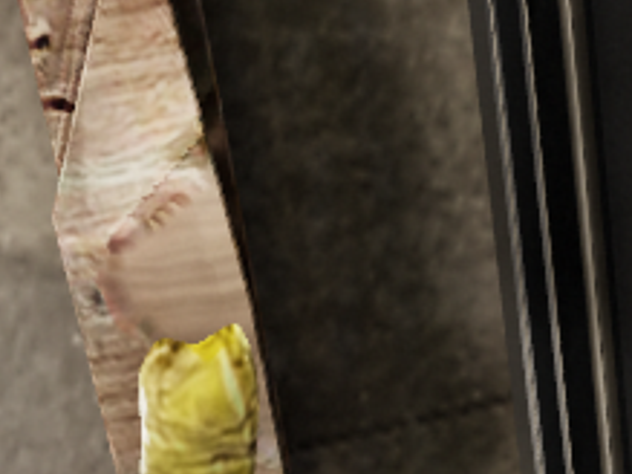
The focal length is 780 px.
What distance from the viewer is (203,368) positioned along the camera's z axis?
0.147m

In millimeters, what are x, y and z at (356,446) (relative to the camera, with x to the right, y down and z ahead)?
(8, 55, 223)

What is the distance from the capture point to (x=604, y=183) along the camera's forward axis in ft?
0.555

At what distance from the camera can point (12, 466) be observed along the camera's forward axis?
205mm

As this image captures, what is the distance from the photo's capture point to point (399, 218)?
0.684ft

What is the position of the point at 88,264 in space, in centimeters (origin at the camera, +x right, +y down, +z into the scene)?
(-5.0, 0.6, 16.5)

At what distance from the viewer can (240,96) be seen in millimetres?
192

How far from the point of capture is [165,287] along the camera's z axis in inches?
6.67

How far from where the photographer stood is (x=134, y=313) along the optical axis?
0.169 metres

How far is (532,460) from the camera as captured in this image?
200 mm

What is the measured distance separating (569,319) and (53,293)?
0.121m

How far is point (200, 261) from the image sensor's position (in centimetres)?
16.9

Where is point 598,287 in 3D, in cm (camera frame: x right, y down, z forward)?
(5.4, 0.9, 17.5)
